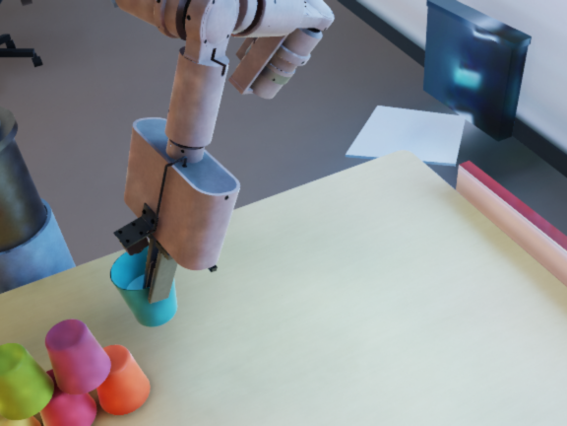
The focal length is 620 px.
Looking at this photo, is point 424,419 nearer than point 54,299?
Yes

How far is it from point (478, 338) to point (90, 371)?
560mm

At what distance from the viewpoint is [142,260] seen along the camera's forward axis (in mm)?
769

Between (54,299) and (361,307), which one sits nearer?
(361,307)

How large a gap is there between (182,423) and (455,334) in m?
0.42

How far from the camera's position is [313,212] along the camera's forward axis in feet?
3.88

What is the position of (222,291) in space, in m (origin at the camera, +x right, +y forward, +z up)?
(-0.103, 1.047, -0.133)

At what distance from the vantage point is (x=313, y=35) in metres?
0.79

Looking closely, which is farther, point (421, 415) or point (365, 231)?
point (365, 231)

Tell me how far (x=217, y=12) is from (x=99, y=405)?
0.62 m

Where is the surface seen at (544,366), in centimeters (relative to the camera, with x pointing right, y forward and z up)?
(36.8, 88.3, -21.6)

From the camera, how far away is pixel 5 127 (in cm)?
101.4

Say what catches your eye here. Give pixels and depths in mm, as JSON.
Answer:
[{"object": "green plastic cup", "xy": [20, 384], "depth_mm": 767}, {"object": "pink plastic cup", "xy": [77, 353], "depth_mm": 781}, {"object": "orange red plastic cup", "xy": [118, 396], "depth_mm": 859}]

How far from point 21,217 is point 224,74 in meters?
0.67

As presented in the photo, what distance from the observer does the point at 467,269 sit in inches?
40.78

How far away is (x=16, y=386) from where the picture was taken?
0.76 m

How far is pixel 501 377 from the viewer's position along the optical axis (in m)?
0.88

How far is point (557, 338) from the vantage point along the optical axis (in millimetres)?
917
